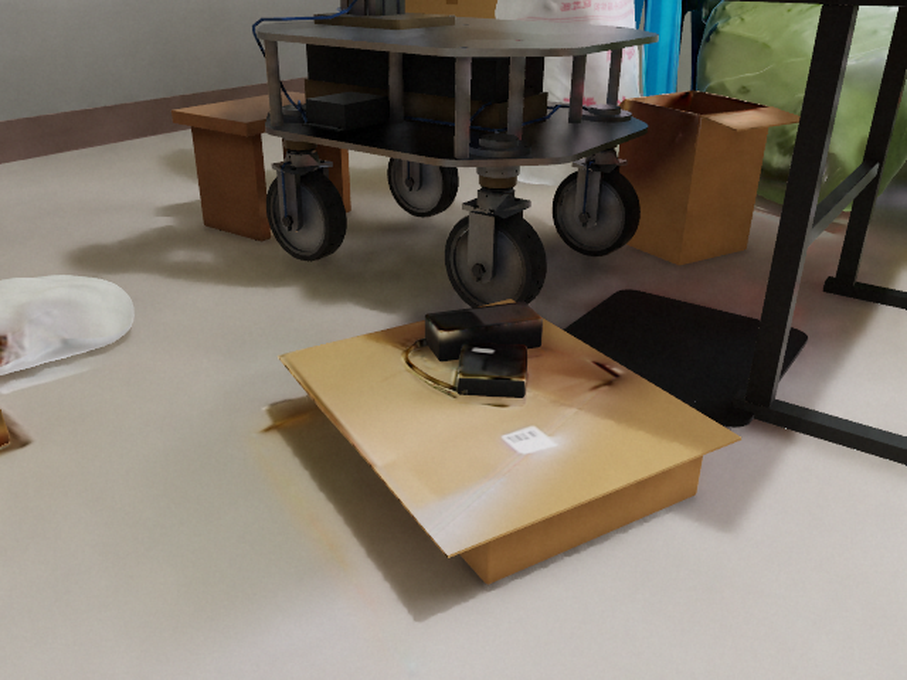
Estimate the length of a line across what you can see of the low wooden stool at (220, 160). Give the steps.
Physical size ≈ 26.0 cm
Edge pixels: (220, 102), (221, 230)
Apparent size = sqrt((221 - 220)^2 + (230 - 102)^2) = 128 px
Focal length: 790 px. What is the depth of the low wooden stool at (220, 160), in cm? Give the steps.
Depth = focal length * physical size / apparent size = 790 * 26.0 / 128 = 160.5 cm
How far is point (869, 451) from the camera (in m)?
0.916
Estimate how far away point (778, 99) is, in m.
1.805
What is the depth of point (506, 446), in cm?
77.2
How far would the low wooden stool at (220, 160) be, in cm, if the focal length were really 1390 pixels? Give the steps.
Depth = focal length * physical size / apparent size = 1390 * 26.0 / 128 = 282.3 cm
